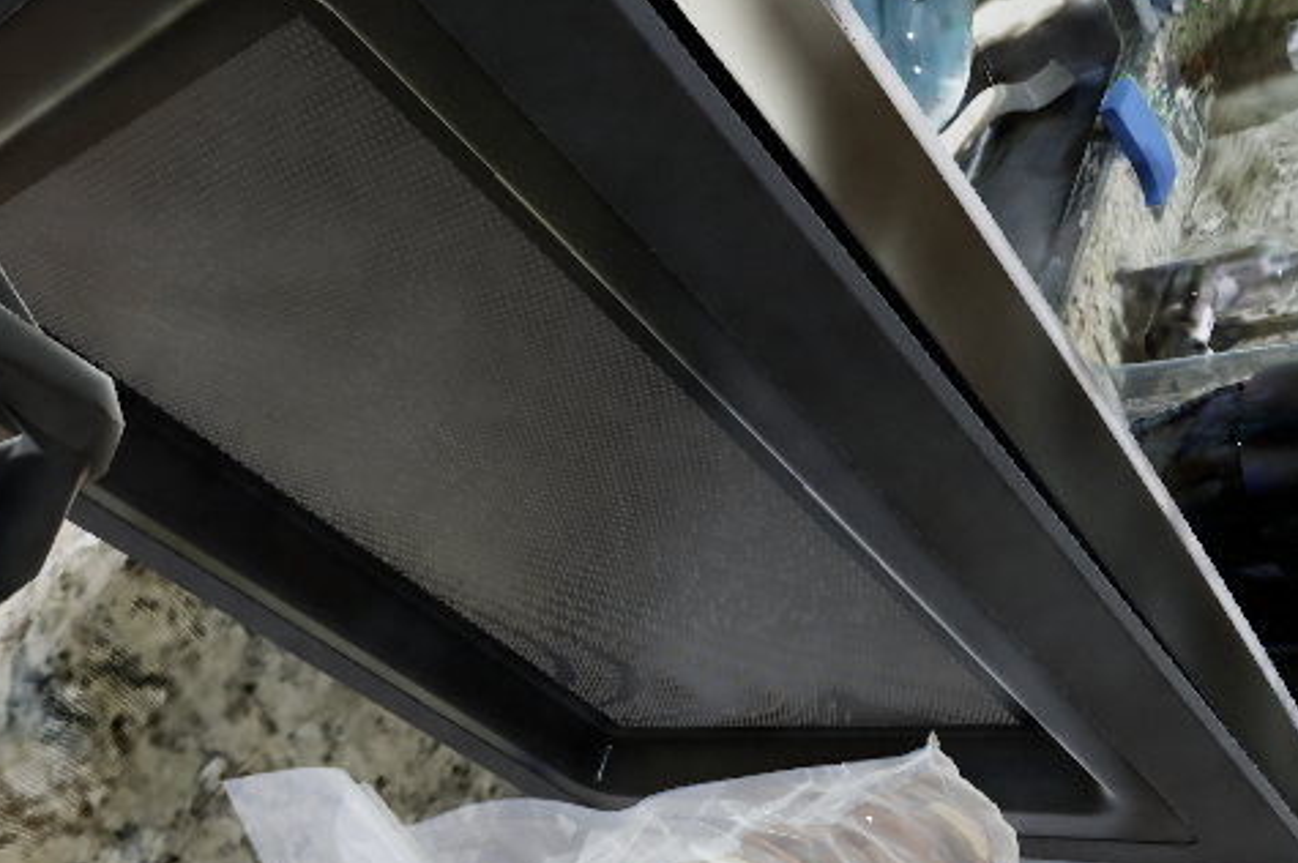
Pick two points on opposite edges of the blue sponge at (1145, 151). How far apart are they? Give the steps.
Physical size ≈ 10.7 cm
Edges: (1112, 85), (1166, 193)
Size in pixels = √((1166 − 1112)² + (193 − 85)²) = 121 px
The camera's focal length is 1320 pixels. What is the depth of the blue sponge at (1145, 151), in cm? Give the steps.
Depth = focal length × physical size ÷ size in pixels = 1320 × 10.7 ÷ 121 = 116.7 cm
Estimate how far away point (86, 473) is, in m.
0.098
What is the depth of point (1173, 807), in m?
0.319
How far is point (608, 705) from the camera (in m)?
0.425
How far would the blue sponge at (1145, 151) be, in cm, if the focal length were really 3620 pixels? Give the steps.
Depth = focal length × physical size ÷ size in pixels = 3620 × 10.7 ÷ 121 = 320.1 cm
